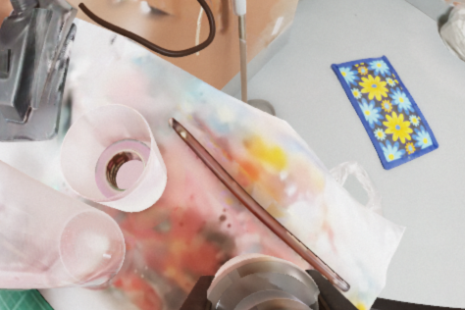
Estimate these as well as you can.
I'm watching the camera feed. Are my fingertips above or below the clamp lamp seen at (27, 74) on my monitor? Below
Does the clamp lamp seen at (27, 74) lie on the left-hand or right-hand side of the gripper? Left
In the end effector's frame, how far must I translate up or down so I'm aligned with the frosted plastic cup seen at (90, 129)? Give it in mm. Up: 28 millimetres
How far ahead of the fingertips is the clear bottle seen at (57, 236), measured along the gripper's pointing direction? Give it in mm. 12 millimetres
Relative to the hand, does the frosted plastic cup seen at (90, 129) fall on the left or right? Left
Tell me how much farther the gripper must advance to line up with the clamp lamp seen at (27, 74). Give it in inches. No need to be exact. 5 inches
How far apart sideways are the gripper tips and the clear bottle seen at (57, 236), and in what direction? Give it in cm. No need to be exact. Left: 8 centimetres
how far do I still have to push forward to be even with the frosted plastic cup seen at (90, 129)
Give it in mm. 86 millimetres
